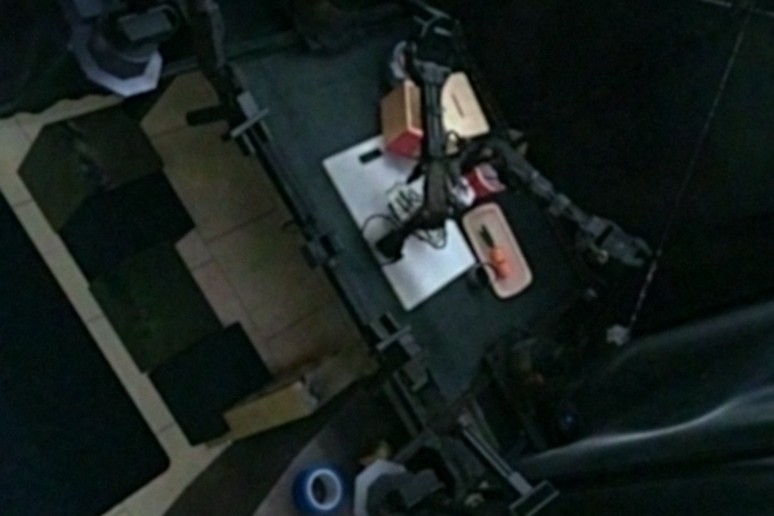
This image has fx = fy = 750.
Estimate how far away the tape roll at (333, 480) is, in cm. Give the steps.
Actual size ≈ 10.9 cm
Edges: (292, 497), (342, 484)
Size in pixels = √((342 - 292)² + (497 - 484)²) = 52 px
Distance = focal length × actual size / size in pixels = 750 × 10.9 / 52 = 157.2 cm
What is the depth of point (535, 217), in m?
1.994
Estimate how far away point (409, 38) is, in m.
1.383
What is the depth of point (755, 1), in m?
1.504
